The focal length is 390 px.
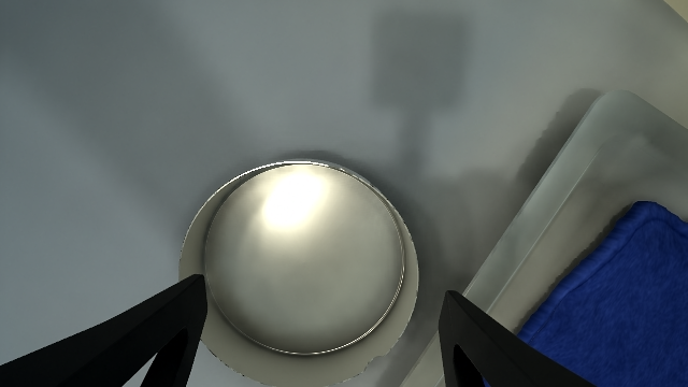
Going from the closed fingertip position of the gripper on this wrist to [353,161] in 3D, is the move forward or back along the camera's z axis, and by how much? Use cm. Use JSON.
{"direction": "forward", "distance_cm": 9.3}

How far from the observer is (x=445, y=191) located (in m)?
0.210

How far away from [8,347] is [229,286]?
13.2 centimetres

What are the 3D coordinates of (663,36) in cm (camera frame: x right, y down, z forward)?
(16.5, -8.1, 20.1)

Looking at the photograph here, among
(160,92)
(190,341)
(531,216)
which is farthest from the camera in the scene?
(160,92)

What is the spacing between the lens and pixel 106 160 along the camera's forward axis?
20.5cm

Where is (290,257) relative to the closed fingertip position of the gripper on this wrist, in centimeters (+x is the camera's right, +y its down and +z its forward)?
(-2.4, 0.4, 9.9)

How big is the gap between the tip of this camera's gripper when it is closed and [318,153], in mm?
106

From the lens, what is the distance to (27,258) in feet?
0.699

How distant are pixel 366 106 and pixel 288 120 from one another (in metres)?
0.041

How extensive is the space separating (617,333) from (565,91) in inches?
5.03

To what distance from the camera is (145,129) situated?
0.667 feet

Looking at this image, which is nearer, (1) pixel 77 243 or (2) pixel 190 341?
(2) pixel 190 341

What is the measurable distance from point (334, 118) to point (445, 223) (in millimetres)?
82

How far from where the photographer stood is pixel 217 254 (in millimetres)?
213

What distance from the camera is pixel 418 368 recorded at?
0.609ft

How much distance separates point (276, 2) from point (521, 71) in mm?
129

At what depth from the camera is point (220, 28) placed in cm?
19.6

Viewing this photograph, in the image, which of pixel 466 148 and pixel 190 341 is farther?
pixel 466 148

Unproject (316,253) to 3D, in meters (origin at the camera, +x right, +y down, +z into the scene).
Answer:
(-0.015, 0.033, 0.213)

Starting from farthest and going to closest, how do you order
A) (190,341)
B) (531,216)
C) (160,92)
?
(160,92)
(531,216)
(190,341)

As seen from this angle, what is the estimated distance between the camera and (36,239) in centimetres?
21.1

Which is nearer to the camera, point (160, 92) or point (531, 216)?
point (531, 216)

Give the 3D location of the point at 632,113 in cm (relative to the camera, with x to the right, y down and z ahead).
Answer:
(12.5, -3.5, 16.9)

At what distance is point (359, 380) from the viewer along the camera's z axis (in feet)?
0.744

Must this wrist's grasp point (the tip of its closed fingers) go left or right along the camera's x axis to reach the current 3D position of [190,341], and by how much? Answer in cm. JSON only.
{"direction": "left", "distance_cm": 3.5}

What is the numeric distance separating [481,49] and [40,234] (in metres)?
0.253
